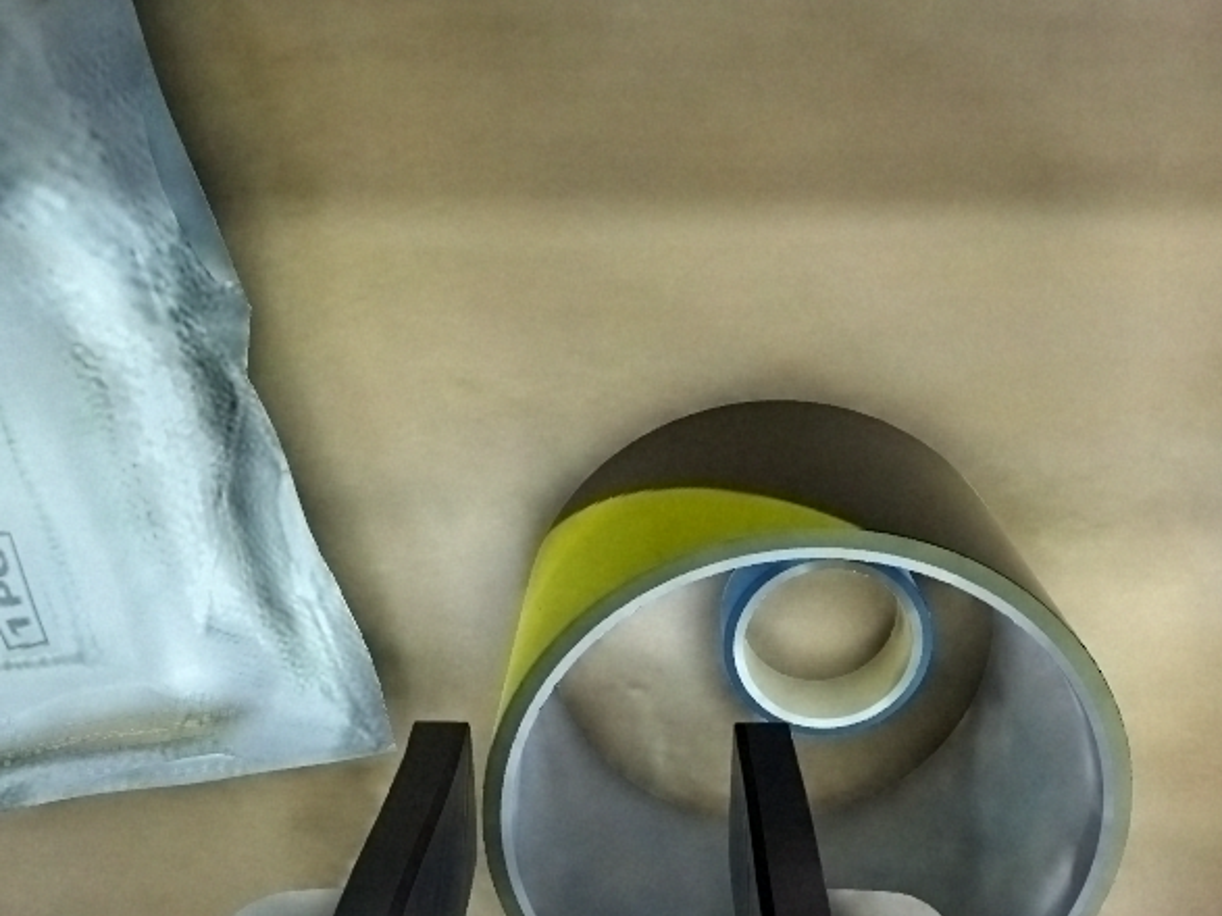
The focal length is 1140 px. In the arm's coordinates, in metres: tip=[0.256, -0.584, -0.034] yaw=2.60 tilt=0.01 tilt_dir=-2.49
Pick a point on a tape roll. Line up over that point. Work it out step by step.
Tape roll: pixel (989, 844)
Going straight down, the gripper lands at: (619, 581)
Gap right in the picture ≈ 0.059 m
Gap up in the picture ≈ -0.032 m
Picture right, in the arm's axes = (cos(yaw), sin(yaw)) = (cos(2.60), sin(2.60)) = (-0.857, 0.516)
Picture up, in the arm's axes = (-sin(yaw), cos(yaw)) = (-0.516, -0.857)
Move = gap right × picture right + gap up × picture up = 0.059 × (-0.857, 0.516) + (-0.032) × (-0.516, -0.857) = (-0.034, 0.058) m
Target = tip + move = (0.256, -0.584) + (-0.034, 0.058) = (0.222, -0.526) m
Length of the move = √((-0.034)² + 0.058²) = 0.067 m
Lined up already (within 0.02 m)? 0.067 ≥ 0.02, so no
